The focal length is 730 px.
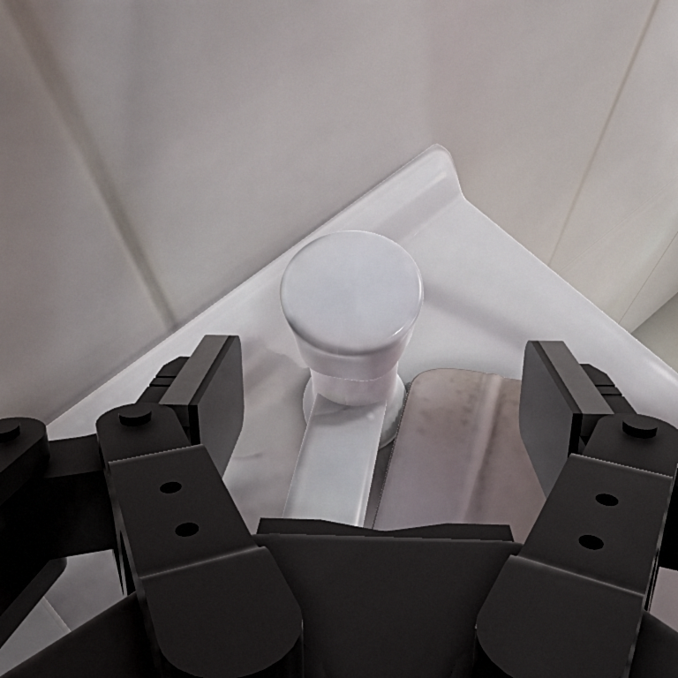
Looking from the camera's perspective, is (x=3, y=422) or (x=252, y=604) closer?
(x=252, y=604)

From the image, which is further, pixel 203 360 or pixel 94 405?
pixel 94 405

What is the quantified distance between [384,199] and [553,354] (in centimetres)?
15.8

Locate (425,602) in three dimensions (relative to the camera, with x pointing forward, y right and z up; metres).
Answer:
(0.076, 0.009, -0.027)

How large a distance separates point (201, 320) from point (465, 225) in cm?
11.7

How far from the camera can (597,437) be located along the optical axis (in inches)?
4.22

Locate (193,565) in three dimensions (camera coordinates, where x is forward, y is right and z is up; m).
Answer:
(0.069, -0.014, -0.021)

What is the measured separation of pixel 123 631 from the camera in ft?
0.236

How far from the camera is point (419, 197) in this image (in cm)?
29.6

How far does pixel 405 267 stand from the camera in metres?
0.204

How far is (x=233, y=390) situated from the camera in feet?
0.489

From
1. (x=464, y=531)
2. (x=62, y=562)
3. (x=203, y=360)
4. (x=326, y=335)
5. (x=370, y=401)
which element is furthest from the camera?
(x=370, y=401)

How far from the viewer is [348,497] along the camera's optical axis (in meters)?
0.215

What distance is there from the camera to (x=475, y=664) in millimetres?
61

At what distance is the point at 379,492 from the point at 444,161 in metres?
0.134

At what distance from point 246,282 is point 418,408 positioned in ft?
0.256

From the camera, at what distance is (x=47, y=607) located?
0.201m

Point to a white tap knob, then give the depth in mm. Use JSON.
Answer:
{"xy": [356, 273], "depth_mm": 202}
